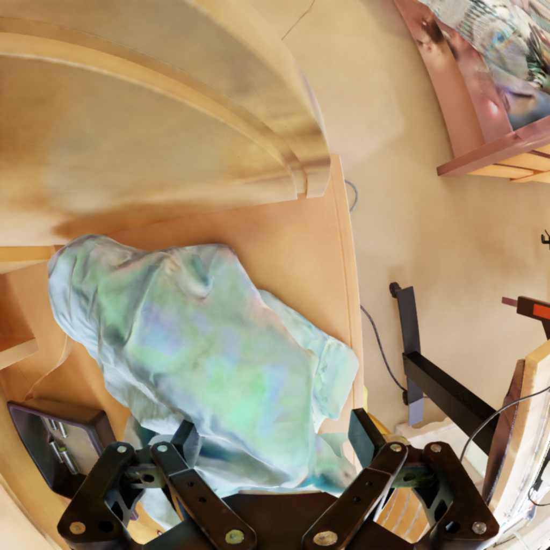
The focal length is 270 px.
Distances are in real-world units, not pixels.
Prompt: Distance of point (211, 172) relative to point (385, 389)?
Response: 121.1cm

Prompt: Does point (371, 279) or point (211, 172) sit farther from the camera?
Response: Point (371, 279)

Prompt: How much distance separates the camera from point (385, 389)?
Response: 105.9cm

Prompt: Please report the distance between the lens and point (130, 440).
Response: 17.8cm

Prompt: I'm checking: point (438, 101) further than 60cm from the camera? (Y/N)
Response: Y

Prompt: Can you tell how far point (68, 310) is from the camera?
Response: 13.3cm

Prompt: How far does point (283, 399) lie from the point of view of this shot?
Response: 12.6cm

